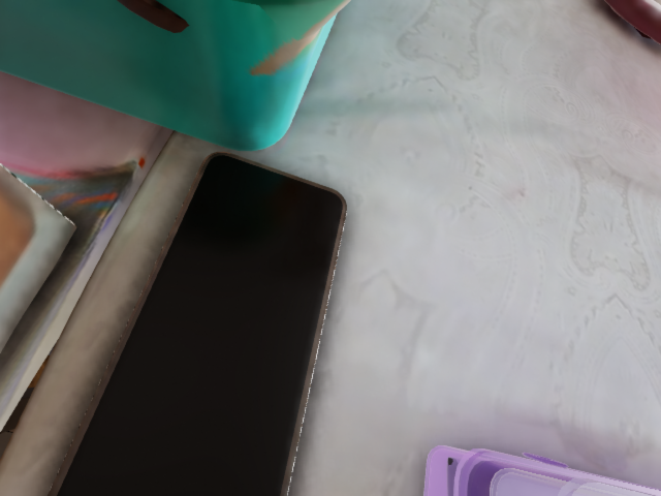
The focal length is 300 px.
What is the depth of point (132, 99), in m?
0.128
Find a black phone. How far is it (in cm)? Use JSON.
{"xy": [229, 385], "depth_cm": 10.8}
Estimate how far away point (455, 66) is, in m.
0.232
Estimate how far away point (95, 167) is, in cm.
14.5
